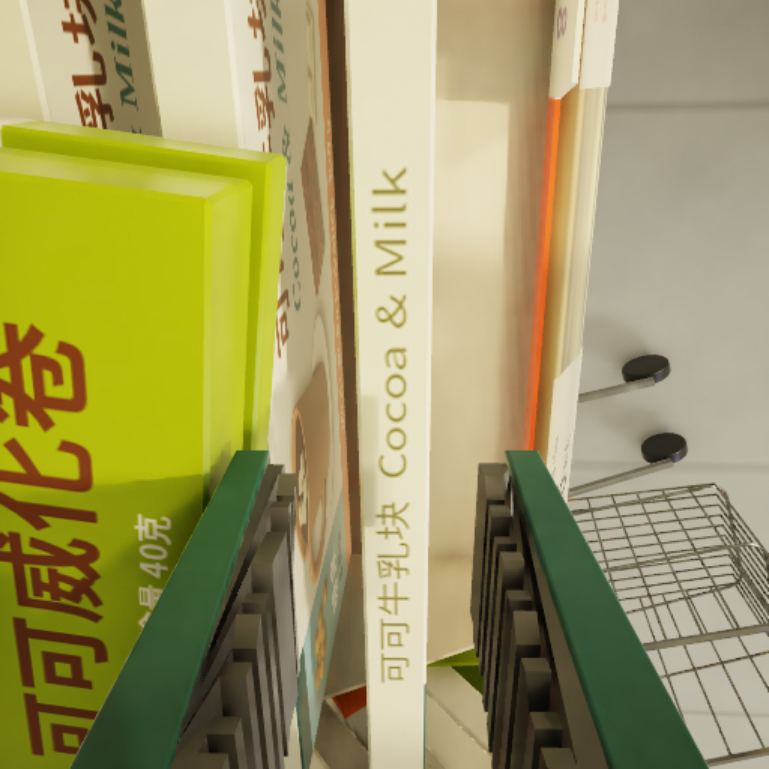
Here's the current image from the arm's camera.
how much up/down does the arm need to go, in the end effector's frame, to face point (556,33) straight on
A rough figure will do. up by 6cm
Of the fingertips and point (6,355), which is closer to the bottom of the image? the fingertips
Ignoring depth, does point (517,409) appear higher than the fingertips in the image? yes
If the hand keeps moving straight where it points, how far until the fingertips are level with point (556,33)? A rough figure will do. 10cm
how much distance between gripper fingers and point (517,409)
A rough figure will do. 12cm
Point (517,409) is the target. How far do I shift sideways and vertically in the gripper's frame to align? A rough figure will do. right by 4cm, down by 3cm
